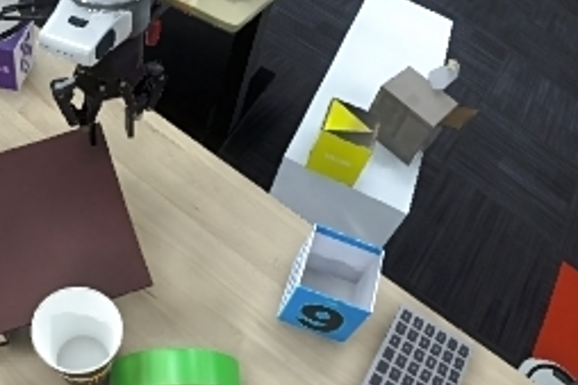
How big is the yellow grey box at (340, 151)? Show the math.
Actual size ~ 16.0 cm
Edge pixels: (330, 177), (358, 107)
Size in the image = sqrt((358 - 330)**2 + (177 - 107)**2) = 75 px
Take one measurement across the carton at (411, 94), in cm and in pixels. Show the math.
Actual size ~ 16.2 cm
Edge pixels: (397, 75), (438, 131)
Size in the image = sqrt((438 - 397)**2 + (131 - 75)**2) = 69 px
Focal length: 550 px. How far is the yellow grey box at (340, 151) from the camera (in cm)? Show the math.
Distance from the camera = focal length * actual size / size in the image = 550 * 16.0 / 75 = 117.3 cm
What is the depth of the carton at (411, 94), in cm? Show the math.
Distance from the camera = focal length * actual size / size in the image = 550 * 16.2 / 69 = 129.1 cm
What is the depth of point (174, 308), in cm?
64.2
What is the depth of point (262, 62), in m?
2.325
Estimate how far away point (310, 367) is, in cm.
63.8
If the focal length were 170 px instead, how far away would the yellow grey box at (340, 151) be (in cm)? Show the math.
Distance from the camera = focal length * actual size / size in the image = 170 * 16.0 / 75 = 36.3 cm
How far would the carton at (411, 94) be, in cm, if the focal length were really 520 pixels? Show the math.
Distance from the camera = focal length * actual size / size in the image = 520 * 16.2 / 69 = 122.1 cm
